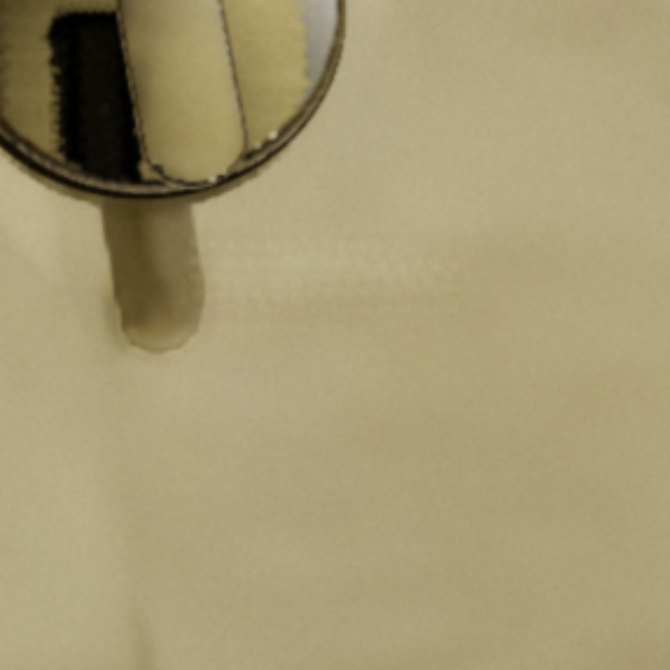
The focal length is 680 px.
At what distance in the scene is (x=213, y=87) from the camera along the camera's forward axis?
11.4 cm

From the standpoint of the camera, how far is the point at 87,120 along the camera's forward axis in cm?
14.7

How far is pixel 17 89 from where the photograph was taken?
14.1 cm

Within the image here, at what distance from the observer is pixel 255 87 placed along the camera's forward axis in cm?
15.4

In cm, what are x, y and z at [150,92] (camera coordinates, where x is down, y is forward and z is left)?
(-4.3, 11.2, 3.2)

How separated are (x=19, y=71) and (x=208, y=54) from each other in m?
0.06

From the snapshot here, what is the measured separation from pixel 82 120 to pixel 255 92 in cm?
4.2

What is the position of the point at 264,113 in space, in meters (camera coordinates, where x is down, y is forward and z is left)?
(-0.053, 0.156, 0.016)

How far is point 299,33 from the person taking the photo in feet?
0.51

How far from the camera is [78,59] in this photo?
0.14m

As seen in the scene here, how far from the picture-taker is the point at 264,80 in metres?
0.15

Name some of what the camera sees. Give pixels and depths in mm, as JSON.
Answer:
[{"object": "chrome shower valve lever", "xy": [173, 10], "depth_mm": 111}]

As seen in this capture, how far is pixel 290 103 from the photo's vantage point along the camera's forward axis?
15.7 centimetres
